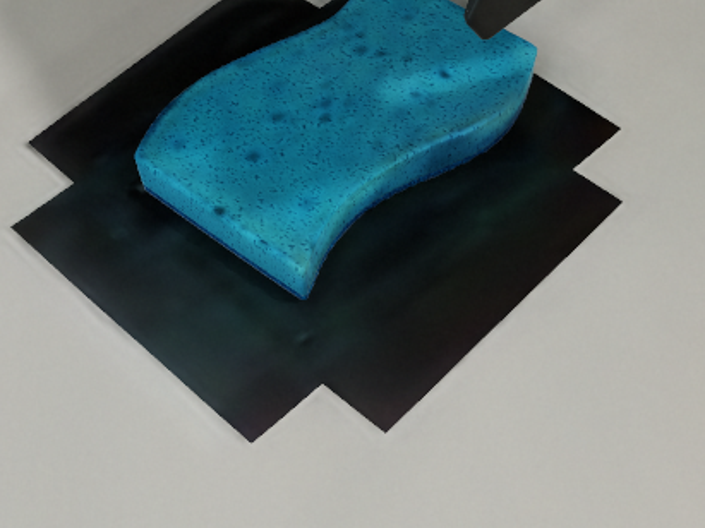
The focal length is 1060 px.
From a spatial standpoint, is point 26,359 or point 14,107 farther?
point 14,107

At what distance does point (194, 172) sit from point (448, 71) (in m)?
0.084

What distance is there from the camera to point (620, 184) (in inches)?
12.97

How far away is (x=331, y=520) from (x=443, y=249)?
0.294 ft

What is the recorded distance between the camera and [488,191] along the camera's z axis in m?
0.327

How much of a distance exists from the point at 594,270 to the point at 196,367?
0.117 metres

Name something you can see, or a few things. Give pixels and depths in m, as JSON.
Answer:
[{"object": "blue sponge", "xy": [352, 79], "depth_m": 0.330}]

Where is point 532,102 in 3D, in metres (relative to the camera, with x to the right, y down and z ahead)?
(0.056, -0.050, 0.347)

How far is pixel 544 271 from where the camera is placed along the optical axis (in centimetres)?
31.1

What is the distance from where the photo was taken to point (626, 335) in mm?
300

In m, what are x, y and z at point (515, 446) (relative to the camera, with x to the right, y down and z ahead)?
(0.042, 0.048, 0.280)

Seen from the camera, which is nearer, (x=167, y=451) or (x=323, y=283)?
(x=167, y=451)

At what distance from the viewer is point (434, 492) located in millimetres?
273

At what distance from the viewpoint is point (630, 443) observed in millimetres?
282

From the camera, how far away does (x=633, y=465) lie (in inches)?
10.95

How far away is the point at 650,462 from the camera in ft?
0.915

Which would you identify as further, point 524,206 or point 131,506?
point 524,206

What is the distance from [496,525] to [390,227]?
3.76 inches
